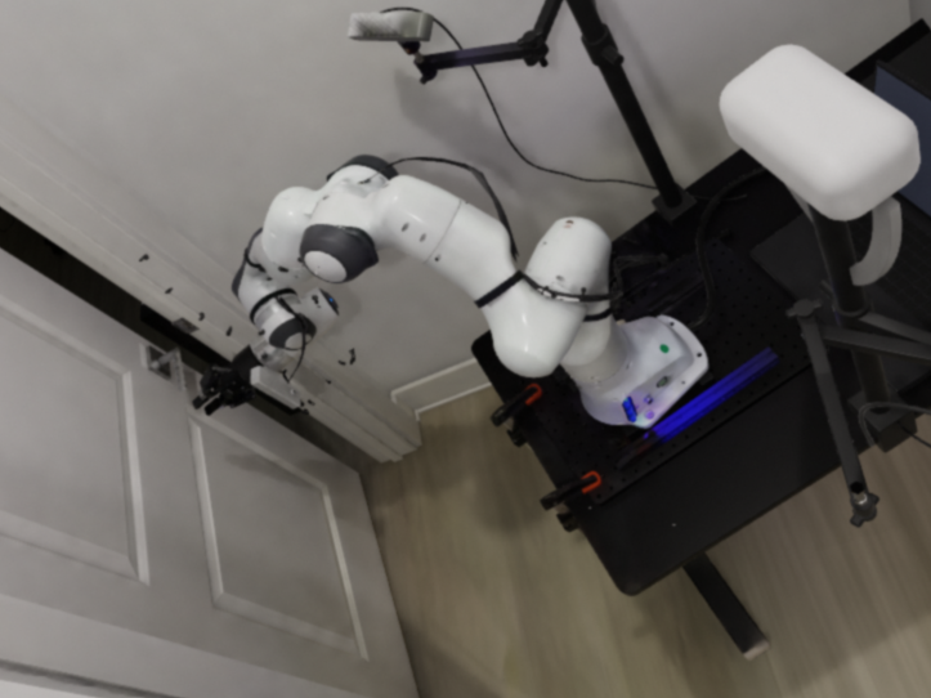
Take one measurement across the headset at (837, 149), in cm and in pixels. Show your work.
True span ~ 20.8 cm
Opposite edges: (762, 58), (901, 225)
Span in the image = sqrt((901 - 762)**2 + (225 - 58)**2) = 217 px
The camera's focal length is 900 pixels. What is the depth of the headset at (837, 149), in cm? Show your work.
Depth = focal length * true span / span in the image = 900 * 20.8 / 217 = 86.3 cm
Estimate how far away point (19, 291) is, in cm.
173.7
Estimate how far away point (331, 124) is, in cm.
178.3
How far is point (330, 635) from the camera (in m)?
2.106
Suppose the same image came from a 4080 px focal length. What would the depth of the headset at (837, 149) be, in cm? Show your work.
Depth = focal length * true span / span in the image = 4080 * 20.8 / 217 = 391.1 cm
